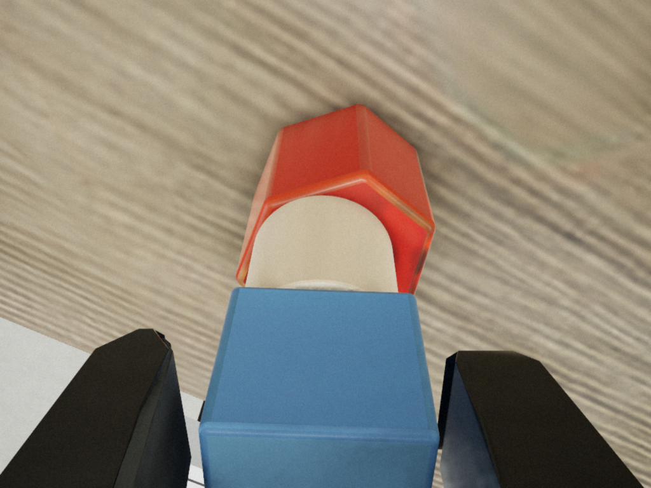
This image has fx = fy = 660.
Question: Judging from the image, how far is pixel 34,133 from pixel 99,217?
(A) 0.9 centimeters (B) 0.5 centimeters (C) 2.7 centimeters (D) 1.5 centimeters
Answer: (C)

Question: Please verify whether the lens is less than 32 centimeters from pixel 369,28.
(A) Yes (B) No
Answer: (A)

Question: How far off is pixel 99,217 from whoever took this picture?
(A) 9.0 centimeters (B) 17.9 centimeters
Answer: (B)

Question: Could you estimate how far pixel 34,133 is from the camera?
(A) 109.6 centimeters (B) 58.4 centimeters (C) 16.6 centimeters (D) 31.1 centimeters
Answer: (C)

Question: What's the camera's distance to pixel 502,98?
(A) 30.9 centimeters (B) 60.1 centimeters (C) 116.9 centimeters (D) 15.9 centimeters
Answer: (D)

